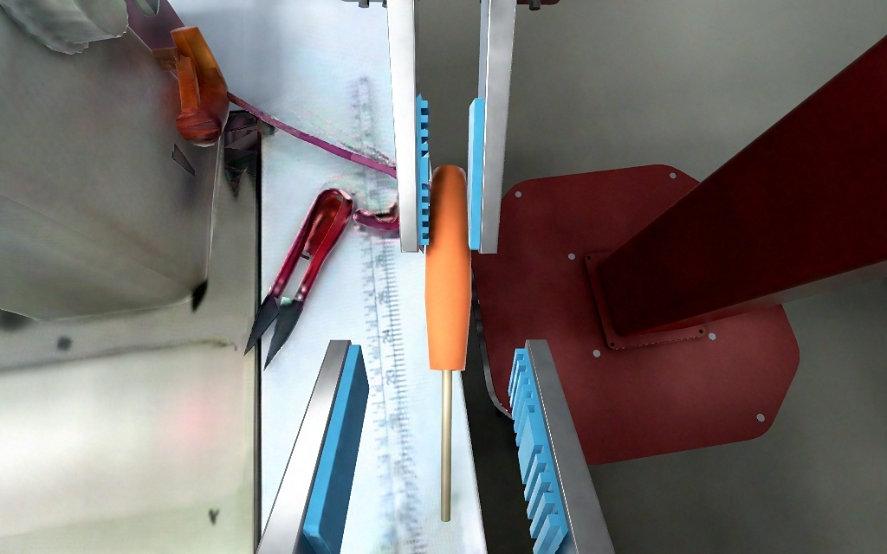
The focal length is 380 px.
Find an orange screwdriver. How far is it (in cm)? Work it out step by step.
Location: (446, 257)
Edges: (447, 165), (447, 521)
Span in pixels = 521 - 165 = 356 px
Actual span ≈ 11.7 cm
Distance = focal length × actual span / span in pixels = 380 × 11.7 / 356 = 12.5 cm
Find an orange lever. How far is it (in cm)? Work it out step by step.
Location: (194, 56)
Edges: (176, 28), (214, 144)
Span in pixels = √((214 - 176)² + (144 - 28)²) = 122 px
Actual span ≈ 6.7 cm
Distance = focal length × actual span / span in pixels = 380 × 6.7 / 122 = 20.9 cm
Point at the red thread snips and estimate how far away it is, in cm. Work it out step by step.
Location: (339, 213)
Edges: (280, 269), (312, 285)
Span in pixels = √((312 - 280)² + (285 - 269)²) = 36 px
Actual span ≈ 2.4 cm
Distance = focal length × actual span / span in pixels = 380 × 2.4 / 36 = 25.3 cm
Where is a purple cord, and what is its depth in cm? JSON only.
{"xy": [255, 111], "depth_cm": 24.2}
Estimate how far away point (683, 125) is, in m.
1.16
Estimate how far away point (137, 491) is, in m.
0.21
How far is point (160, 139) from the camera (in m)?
0.22
